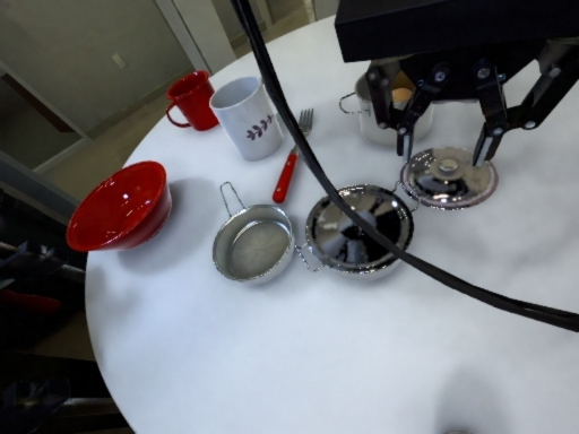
how far the silver pot at <363, 276> from the red bowl at <144, 194>
Options: 1109 mm | 1876 mm | 656 mm | 388 mm
Answer: 388 mm
Estimate the distance from the camera to point <406, 302>.
Options: 446 mm | 1760 mm | 886 mm | 224 mm
Answer: 224 mm
How far away from the viewer does the utensil at <279, 187> sit?
Options: 339 mm | 166 mm
Answer: 339 mm
For my depth test, please say which of the red bowl at <144, 194> and the white mug at <245, 120> is the farther object.
Options: the white mug | the red bowl
Answer: the red bowl
Point <415, 217> vs the red mug at <197, 94>: is the first one farther from the camera?
Options: Yes | No
Answer: No
Could you estimate how far point <227, 399> is from the camera?
Options: 479 mm | 328 mm | 699 mm | 225 mm
Answer: 225 mm
Is it more than 170 mm from the camera to the pan at <255, 250>?
Options: No | Yes
Answer: Yes
